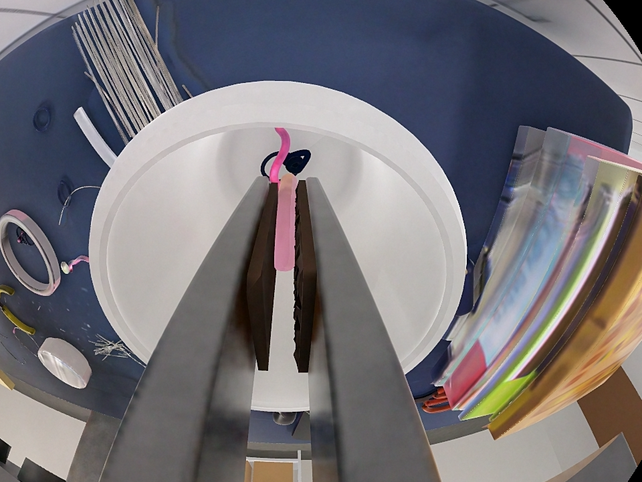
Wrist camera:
Where does the white ring located at (5, 219) sit, left or right, with respect to the gripper?
[A] left
[B] right
A
can u tell if the white strip located at (88, 128) is left or right of gripper
[A] right
[B] left
B
Sideways adjustment for the shiny round lid located at (56, 362)?
[A] 29 centimeters to the left
[B] 29 centimeters to the right
A
Measured only along the gripper's pointing direction, how far away from the fingertips is the white strip located at (88, 128)?
[A] 6 centimeters
[B] 3 centimeters
A
Estimate how far from the lens the white ring located at (5, 219) is.
[A] 60 centimeters
[B] 14 centimeters
[C] 7 centimeters
[D] 29 centimeters
B
